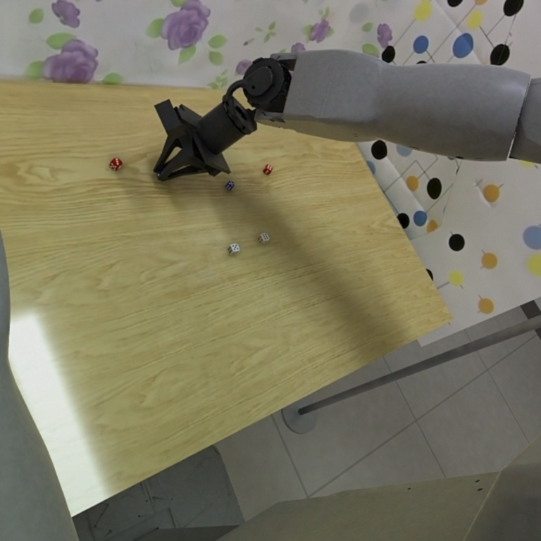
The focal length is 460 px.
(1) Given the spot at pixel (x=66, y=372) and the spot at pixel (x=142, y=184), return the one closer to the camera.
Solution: spot at pixel (x=66, y=372)
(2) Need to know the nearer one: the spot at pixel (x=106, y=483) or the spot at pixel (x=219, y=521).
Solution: spot at pixel (x=106, y=483)
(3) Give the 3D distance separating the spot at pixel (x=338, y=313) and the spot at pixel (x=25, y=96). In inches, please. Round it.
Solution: 24
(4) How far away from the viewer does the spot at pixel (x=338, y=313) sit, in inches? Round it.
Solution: 32
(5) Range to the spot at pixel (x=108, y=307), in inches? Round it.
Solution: 24
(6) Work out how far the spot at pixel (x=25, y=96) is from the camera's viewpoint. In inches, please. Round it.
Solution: 27
